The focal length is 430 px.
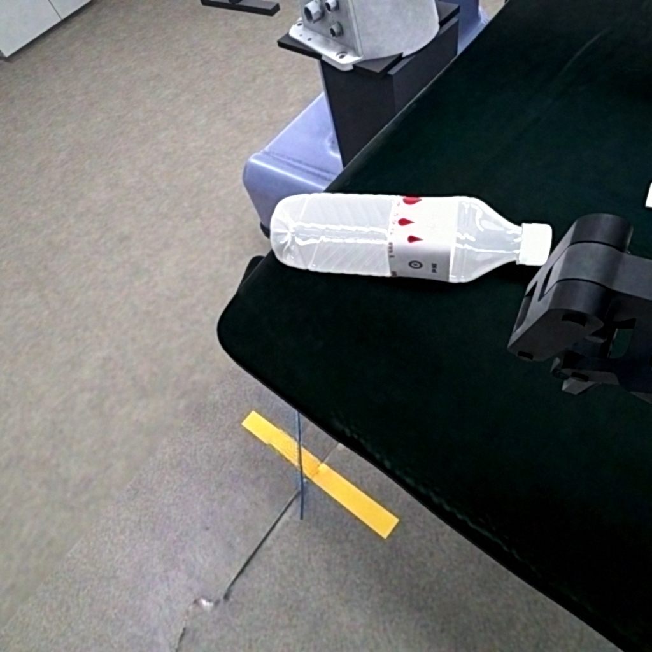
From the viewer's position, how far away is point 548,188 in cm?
40.4

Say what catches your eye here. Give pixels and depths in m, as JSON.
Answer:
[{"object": "clear plastic bottle", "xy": [421, 236], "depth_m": 0.334}]

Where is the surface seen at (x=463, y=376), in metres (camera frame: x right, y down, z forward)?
(0.106, 0.039, 0.329)

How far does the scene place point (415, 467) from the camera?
0.303 metres

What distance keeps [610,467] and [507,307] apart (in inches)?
5.25

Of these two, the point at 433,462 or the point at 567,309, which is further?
the point at 433,462

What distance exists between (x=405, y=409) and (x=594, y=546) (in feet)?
0.459

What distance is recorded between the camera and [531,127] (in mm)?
449

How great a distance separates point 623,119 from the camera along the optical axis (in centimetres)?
42.8

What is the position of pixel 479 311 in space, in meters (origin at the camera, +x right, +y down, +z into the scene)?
(0.127, -0.012, 0.354)

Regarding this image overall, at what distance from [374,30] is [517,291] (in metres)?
0.403

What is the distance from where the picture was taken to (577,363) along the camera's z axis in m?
0.139

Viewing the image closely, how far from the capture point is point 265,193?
1079mm

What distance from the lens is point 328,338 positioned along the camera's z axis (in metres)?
0.371

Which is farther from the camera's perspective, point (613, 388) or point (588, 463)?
point (613, 388)

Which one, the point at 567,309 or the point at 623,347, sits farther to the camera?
the point at 623,347

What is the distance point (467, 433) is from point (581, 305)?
23.3 cm

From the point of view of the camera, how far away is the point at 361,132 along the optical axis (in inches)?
26.84
